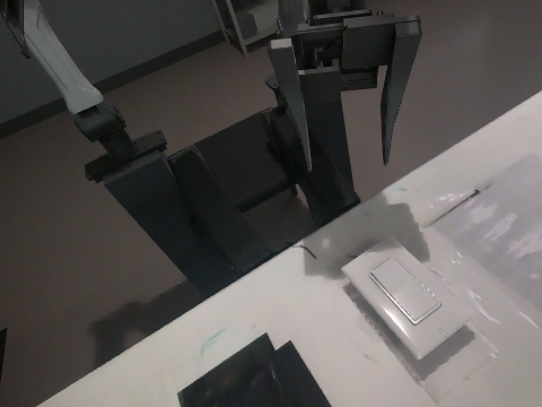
| line length the white switch at pixel <419, 346> to the white switch rocker at pixel <411, 303> (cm) | 3.8 |
| the white switch at pixel <419, 346> grip opening (cm) | 6.6 |
| the white switch rocker width (real) (cm) | 2.7 |
| depth of the white switch rocker (cm) | 30.9 |
